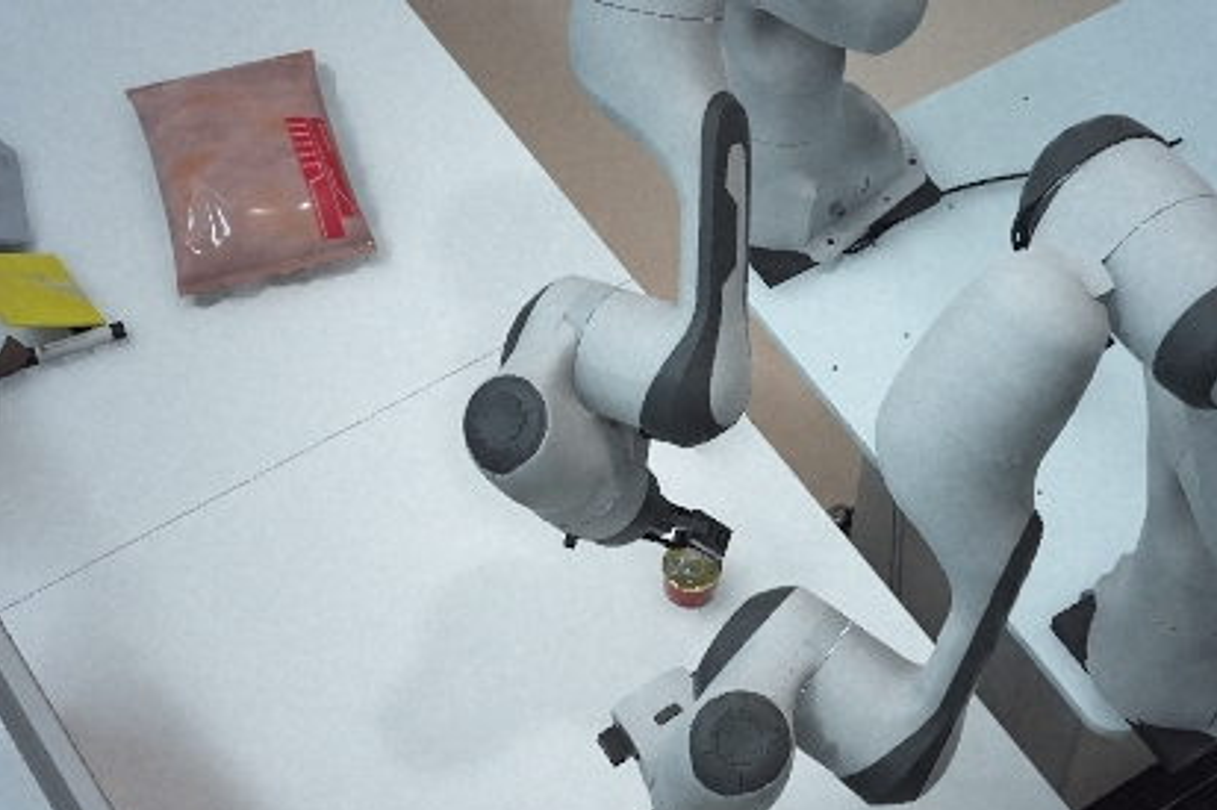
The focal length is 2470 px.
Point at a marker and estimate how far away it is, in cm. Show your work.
Pixel: (104, 334)
Opposite edges: (26, 358), (123, 329)
Apparent size = sqrt((123 - 26)^2 + (358 - 329)^2) = 101 px
True size ≈ 9.1 cm
Distance = focal length * true size / apparent size = 2470 * 9.1 / 101 = 222.5 cm
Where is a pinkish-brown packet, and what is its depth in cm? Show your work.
Pixel: (296, 210)
Opposite edges: (162, 194), (338, 147)
Apparent size = sqrt((338 - 162)^2 + (194 - 147)^2) = 182 px
True size ≈ 17.2 cm
Distance = focal length * true size / apparent size = 2470 * 17.2 / 182 = 233.4 cm
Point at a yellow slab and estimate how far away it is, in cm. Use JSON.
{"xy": [30, 301], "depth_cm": 227.6}
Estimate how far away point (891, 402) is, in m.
1.596
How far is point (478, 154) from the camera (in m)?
2.452
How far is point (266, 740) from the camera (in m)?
2.082
